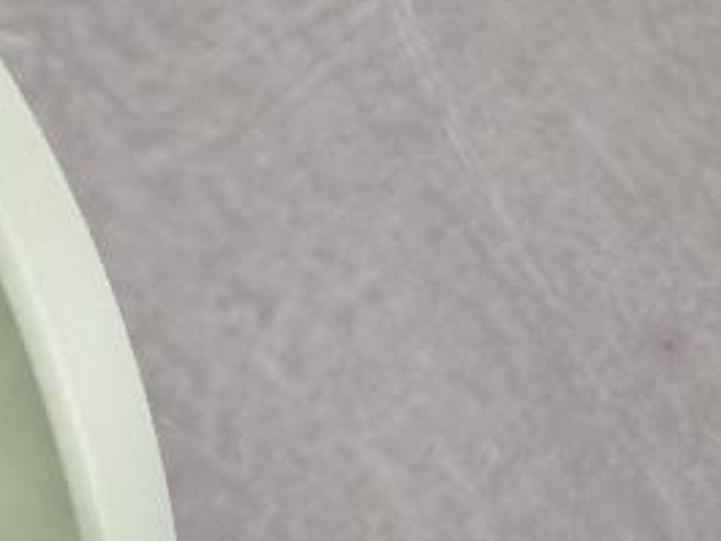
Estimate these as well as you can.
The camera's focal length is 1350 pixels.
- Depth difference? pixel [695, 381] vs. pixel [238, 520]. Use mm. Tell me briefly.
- Looks like 50 mm.
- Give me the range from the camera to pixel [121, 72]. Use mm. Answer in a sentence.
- The depth is 325 mm.
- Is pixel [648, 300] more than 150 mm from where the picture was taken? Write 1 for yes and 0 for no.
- 1
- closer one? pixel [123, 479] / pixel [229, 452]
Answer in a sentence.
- That's pixel [123, 479].
